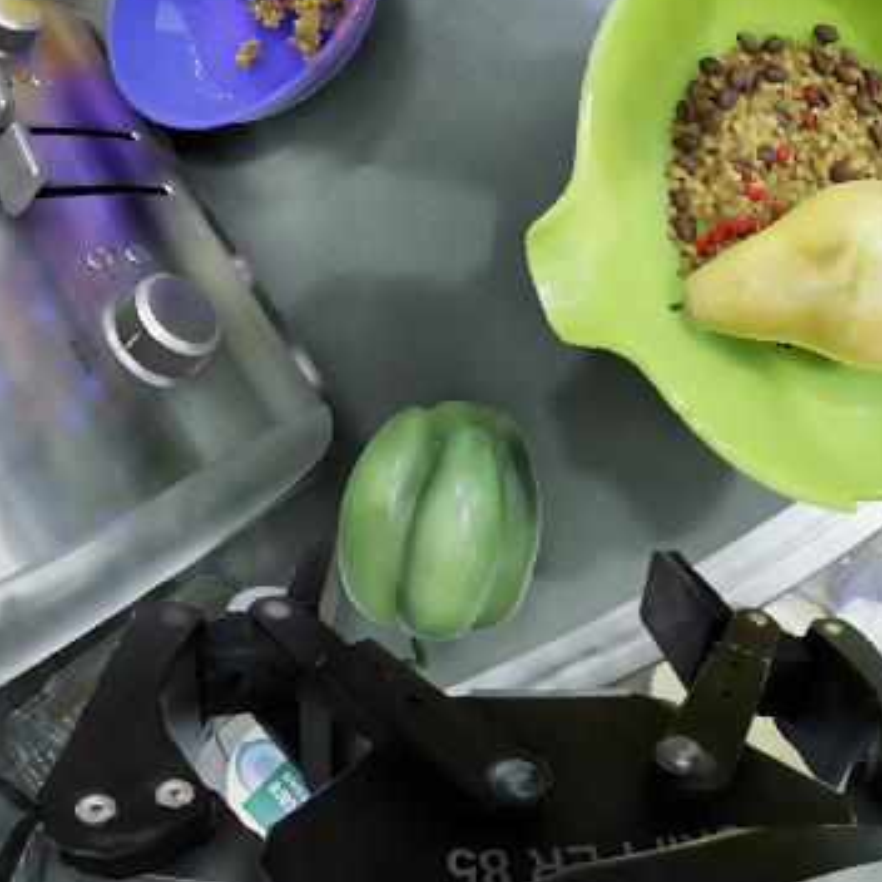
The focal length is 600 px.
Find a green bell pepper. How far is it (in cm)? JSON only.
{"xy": [449, 487], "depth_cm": 19.4}
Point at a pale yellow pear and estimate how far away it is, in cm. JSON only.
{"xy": [858, 239], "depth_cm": 13.5}
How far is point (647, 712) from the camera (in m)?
0.09
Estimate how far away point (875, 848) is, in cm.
2.8
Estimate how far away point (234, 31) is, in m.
0.25
